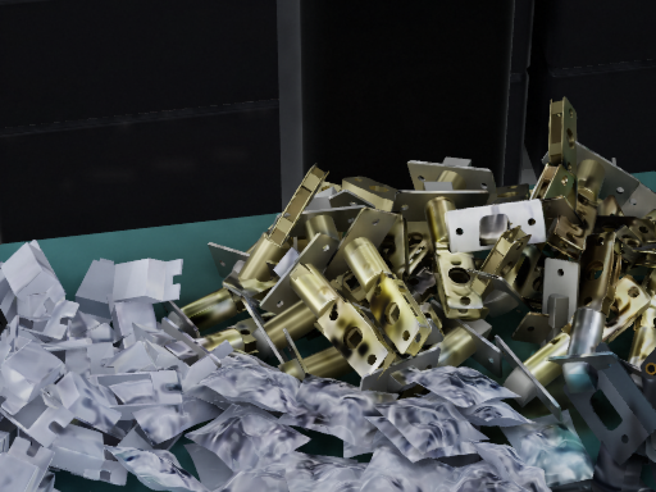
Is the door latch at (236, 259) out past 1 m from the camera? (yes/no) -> Yes
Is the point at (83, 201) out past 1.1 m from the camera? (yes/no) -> Yes
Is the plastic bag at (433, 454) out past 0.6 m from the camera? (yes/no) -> Yes
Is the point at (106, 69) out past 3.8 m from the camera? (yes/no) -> No
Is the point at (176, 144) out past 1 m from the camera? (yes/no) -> Yes
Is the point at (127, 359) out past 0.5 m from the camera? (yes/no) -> Yes
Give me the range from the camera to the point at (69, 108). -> 2.37 m
